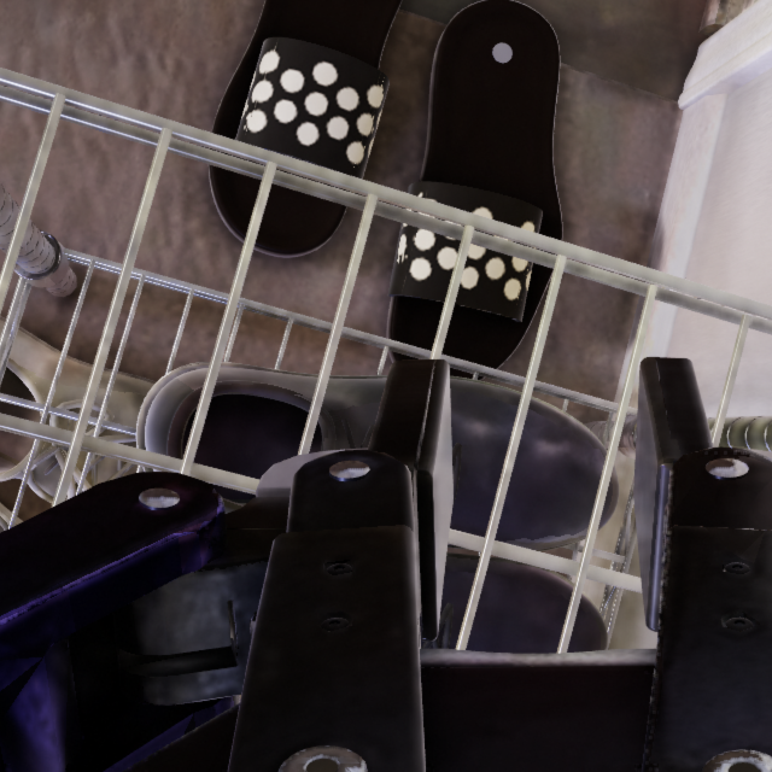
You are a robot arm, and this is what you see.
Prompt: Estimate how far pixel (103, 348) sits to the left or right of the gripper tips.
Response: Looks like 12.1 centimeters to the left.

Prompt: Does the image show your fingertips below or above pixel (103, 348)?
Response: In the image, the fingertips are below pixel (103, 348).

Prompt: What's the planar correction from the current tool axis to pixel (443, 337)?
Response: Shift 2.9 centimeters to the left and 4.9 centimeters down.

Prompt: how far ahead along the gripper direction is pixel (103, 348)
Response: Approximately 18.2 centimeters.

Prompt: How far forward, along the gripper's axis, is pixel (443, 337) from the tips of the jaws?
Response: Approximately 20.6 centimeters.

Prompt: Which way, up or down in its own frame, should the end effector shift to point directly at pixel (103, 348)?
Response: Move down.

